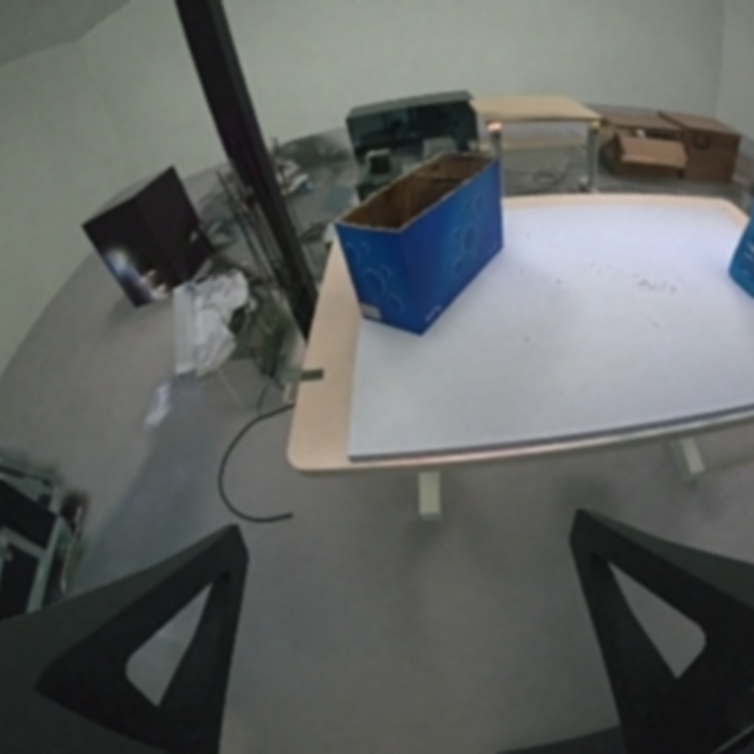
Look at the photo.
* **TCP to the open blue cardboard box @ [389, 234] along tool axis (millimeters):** 344
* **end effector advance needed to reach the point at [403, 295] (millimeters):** 390
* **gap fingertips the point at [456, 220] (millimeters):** 439
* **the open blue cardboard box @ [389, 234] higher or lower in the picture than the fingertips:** higher
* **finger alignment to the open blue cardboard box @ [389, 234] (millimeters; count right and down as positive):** -7, -89
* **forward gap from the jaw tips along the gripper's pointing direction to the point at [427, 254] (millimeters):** 385
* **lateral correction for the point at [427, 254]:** right
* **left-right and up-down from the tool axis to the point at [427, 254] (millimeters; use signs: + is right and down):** 36, -66
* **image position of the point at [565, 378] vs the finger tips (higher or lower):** higher
